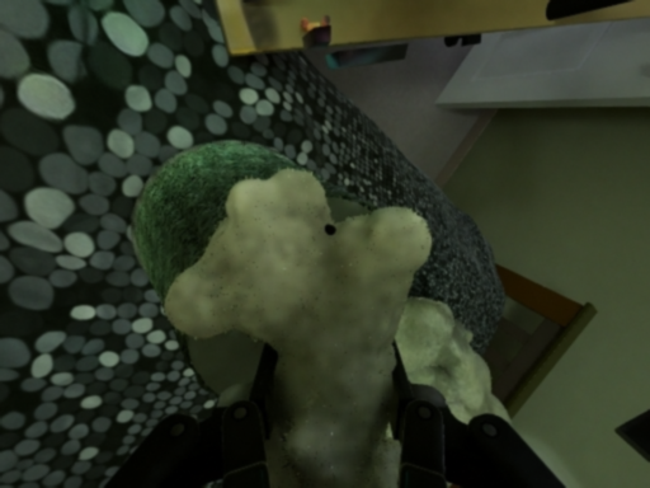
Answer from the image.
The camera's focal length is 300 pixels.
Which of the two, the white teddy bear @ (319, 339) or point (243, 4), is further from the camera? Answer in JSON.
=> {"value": "point (243, 4)"}
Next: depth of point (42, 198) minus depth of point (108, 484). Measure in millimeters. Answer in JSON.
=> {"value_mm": 267}
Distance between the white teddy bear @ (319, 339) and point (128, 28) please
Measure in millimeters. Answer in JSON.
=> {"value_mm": 446}
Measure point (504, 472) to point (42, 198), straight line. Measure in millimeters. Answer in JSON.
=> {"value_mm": 474}
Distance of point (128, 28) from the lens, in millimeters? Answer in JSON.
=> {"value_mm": 355}
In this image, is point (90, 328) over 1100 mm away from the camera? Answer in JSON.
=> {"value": false}
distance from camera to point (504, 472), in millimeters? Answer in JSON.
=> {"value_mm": 84}
